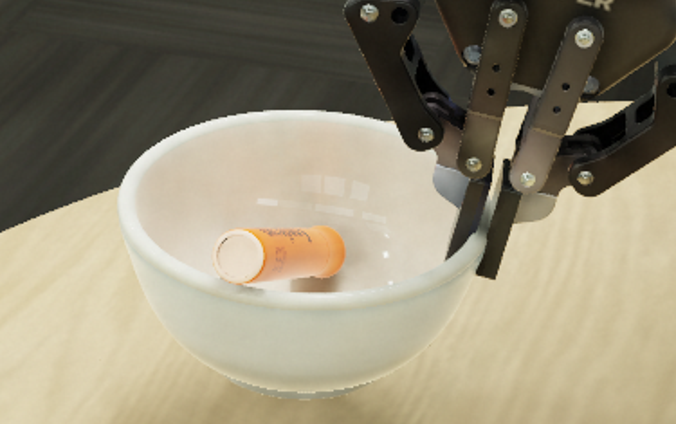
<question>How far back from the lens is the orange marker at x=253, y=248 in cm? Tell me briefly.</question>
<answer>Estimated at 59.2 cm.</answer>
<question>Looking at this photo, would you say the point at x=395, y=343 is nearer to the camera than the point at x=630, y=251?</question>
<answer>yep</answer>
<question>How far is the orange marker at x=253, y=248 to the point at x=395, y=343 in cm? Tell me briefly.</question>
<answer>~6.5 cm</answer>
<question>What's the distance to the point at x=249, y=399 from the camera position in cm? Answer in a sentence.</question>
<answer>Its depth is about 71.4 cm.</answer>
